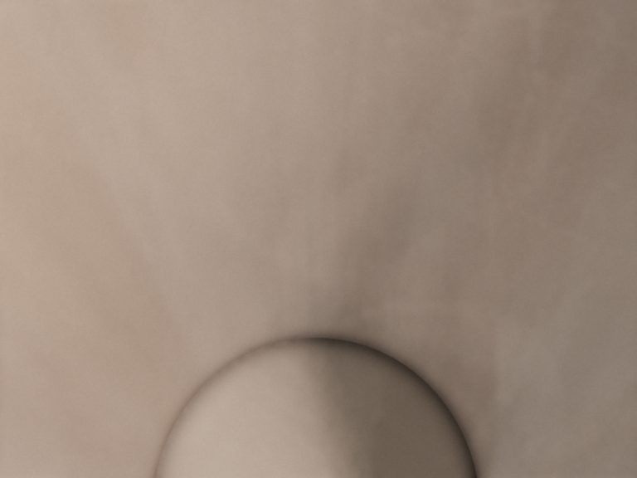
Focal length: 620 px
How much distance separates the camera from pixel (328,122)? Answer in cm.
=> 8.6
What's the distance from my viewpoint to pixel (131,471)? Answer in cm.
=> 10.3
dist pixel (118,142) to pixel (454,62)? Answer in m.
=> 0.042
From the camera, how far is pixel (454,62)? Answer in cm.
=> 7.4
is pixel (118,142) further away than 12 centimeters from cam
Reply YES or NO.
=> NO
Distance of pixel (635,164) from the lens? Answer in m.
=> 0.064
